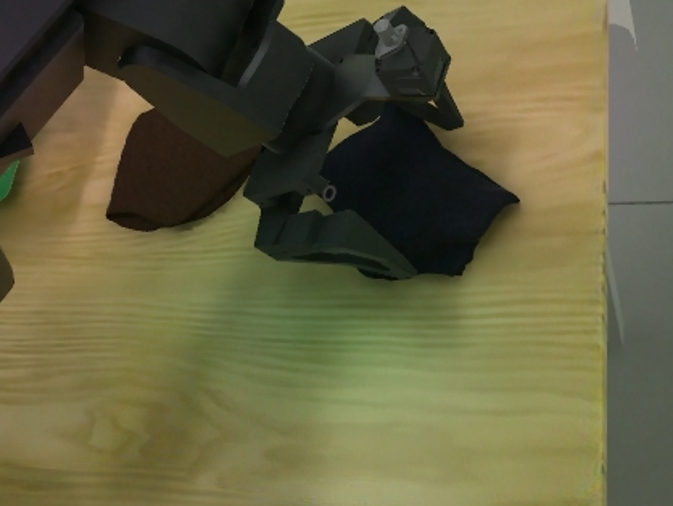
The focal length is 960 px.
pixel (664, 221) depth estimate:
134 centimeters
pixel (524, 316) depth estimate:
54 centimeters
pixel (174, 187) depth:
66 centimeters
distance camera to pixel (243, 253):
63 centimeters
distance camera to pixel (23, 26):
42 centimeters
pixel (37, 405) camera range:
63 centimeters
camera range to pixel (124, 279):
65 centimeters
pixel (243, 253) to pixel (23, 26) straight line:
25 centimeters
